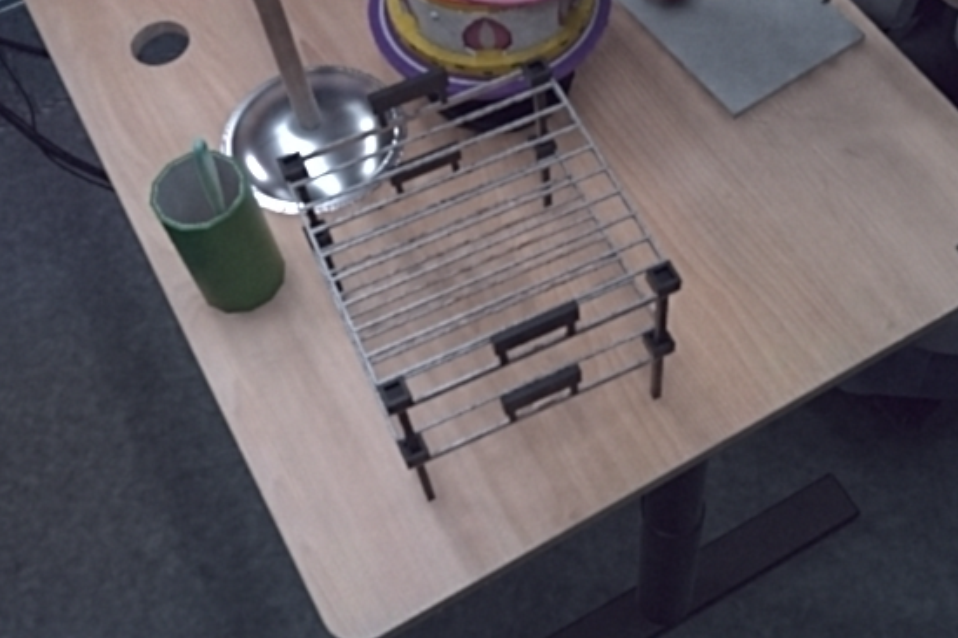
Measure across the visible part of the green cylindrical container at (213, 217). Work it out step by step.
Actual span: about 12.5 cm
Endpoints: (179, 156), (263, 304)
Span in pixels = sqrt((263 - 179)^2 + (304 - 156)^2) = 170 px
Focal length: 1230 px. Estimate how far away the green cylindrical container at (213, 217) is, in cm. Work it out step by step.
Distance = focal length * actual span / span in pixels = 1230 * 12.5 / 170 = 90.4 cm
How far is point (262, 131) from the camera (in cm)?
95.8
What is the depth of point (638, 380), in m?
0.851
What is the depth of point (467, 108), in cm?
96.8
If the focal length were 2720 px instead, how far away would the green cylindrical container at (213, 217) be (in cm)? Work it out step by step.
Distance = focal length * actual span / span in pixels = 2720 * 12.5 / 170 = 200.0 cm
